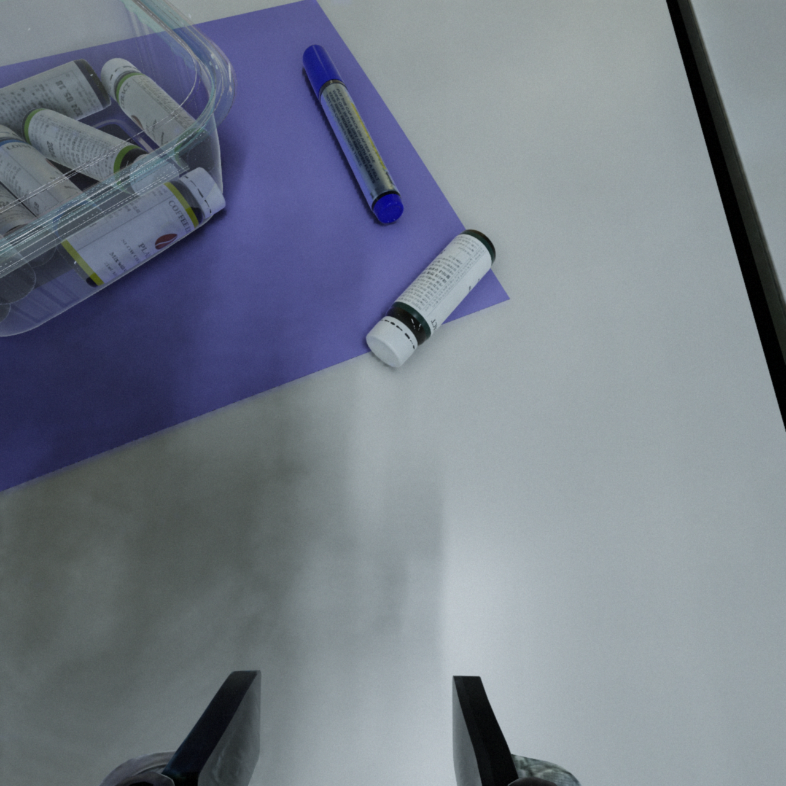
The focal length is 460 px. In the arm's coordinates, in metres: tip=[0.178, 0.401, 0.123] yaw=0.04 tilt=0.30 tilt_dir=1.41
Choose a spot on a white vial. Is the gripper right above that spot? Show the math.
White vial: at (464, 258)
Spot straight below the gripper: (359, 657)
Error right in the picture: about 0.046 m
Error up in the picture: about 0.170 m
Picture right, in the arm's axes = (cos(yaw), sin(yaw)) = (cos(0.04), sin(0.04)) = (0.999, 0.040)
Picture up, in the arm's axes = (-sin(yaw), cos(yaw)) = (-0.040, 0.999)
Move = error right * picture right + error up * picture up = 0.046 * (0.999, 0.040) + 0.170 * (-0.040, 0.999) = (0.039, 0.172) m
New position = tip + move = (0.178, 0.401) + (0.039, 0.172) = (0.217, 0.573) m
Distance to move = sqrt(0.039^2 + 0.172^2) = 0.176 m
Lined up (within 0.02 m)? 0.176 >= 0.02, so no
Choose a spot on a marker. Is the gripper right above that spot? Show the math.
Marker: at (388, 199)
Spot straight below the gripper: (359, 657)
Error right in the picture: about 0.009 m
Error up in the picture: about 0.210 m
Picture right, in the arm's axes = (cos(yaw), sin(yaw)) = (cos(0.04), sin(0.04)) = (0.999, 0.040)
Picture up, in the arm's axes = (-sin(yaw), cos(yaw)) = (-0.040, 0.999)
Move = error right * picture right + error up * picture up = 0.009 * (0.999, 0.040) + 0.210 * (-0.040, 0.999) = (0.001, 0.210) m
New position = tip + move = (0.178, 0.401) + (0.001, 0.210) = (0.179, 0.611) m
Distance to move = sqrt(0.001^2 + 0.210^2) = 0.210 m
Lined up (within 0.02 m)? 0.210 >= 0.02, so no
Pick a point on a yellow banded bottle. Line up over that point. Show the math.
Yellow banded bottle: at (110, 269)
Spot straight below the gripper: (359, 657)
Error right in the picture: about -0.120 m
Error up in the picture: about 0.162 m
Picture right, in the arm's axes = (cos(yaw), sin(yaw)) = (cos(0.04), sin(0.04)) = (0.999, 0.040)
Picture up, in the arm's axes = (-sin(yaw), cos(yaw)) = (-0.040, 0.999)
Move = error right * picture right + error up * picture up = -0.120 * (0.999, 0.040) + 0.162 * (-0.040, 0.999) = (-0.126, 0.157) m
New position = tip + move = (0.178, 0.401) + (-0.126, 0.157) = (0.052, 0.558) m
Distance to move = sqrt((-0.126)^2 + 0.157^2) = 0.201 m
Lined up before the move (within 0.02 m)? 0.201 >= 0.02, so no
